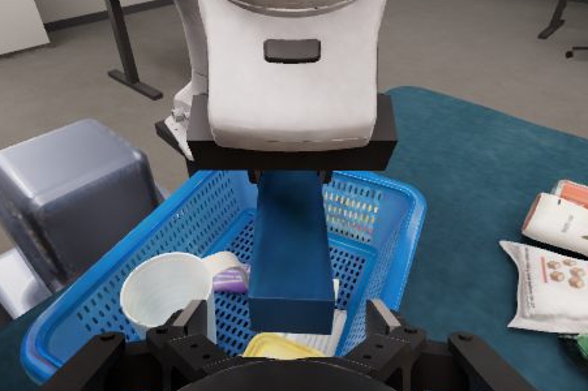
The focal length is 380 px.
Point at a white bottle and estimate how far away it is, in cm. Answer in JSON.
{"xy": [557, 219], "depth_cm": 48.0}
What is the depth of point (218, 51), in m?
0.146
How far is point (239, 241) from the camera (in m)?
0.518
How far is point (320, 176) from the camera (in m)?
0.322
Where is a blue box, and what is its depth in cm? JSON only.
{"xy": [295, 235], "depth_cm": 27.0}
